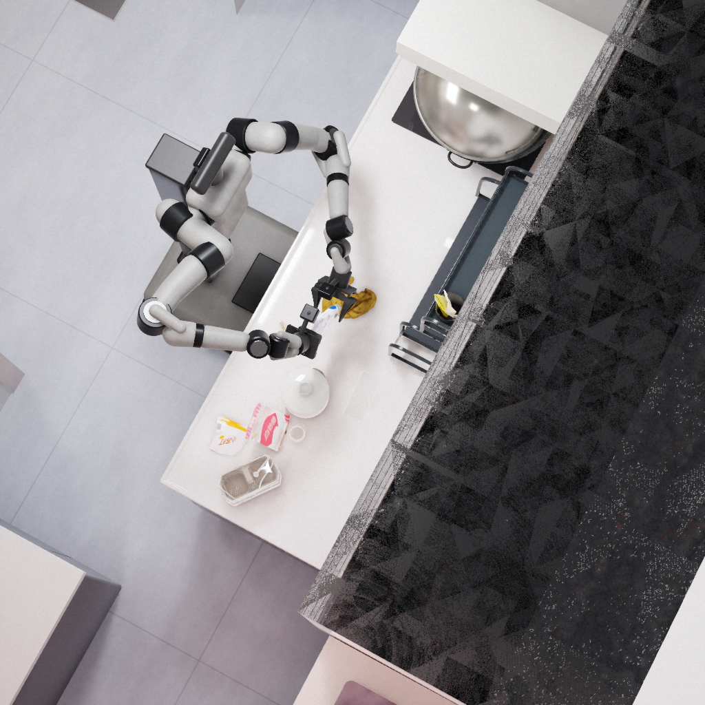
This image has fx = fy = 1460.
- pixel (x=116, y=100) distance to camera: 535 cm.
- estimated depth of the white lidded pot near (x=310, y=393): 420 cm.
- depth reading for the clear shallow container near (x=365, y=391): 430 cm.
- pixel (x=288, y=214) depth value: 526 cm.
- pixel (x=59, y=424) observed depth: 511 cm.
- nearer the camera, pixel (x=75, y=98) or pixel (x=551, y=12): Pixel (x=551, y=12).
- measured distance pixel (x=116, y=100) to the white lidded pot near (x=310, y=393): 172 cm.
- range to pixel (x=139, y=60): 538 cm.
